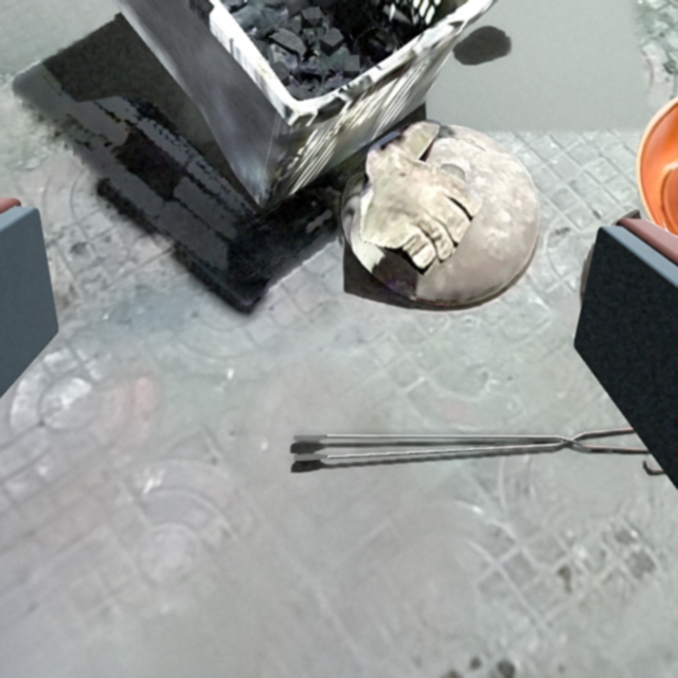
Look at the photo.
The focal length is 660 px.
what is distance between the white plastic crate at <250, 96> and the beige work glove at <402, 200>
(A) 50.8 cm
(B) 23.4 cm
(B)
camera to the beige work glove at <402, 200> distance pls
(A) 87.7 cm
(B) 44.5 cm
(A)
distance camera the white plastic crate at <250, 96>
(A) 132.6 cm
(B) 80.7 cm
(B)
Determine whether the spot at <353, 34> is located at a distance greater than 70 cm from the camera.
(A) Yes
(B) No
(A)
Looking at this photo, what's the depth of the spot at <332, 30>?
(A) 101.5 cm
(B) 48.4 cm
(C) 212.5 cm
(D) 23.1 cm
(A)
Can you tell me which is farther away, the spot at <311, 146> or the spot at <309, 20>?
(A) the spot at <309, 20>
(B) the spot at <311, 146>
(A)
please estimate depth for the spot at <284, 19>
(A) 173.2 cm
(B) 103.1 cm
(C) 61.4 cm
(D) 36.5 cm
(B)
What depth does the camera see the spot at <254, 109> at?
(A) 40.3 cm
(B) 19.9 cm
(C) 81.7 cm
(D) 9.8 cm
(C)
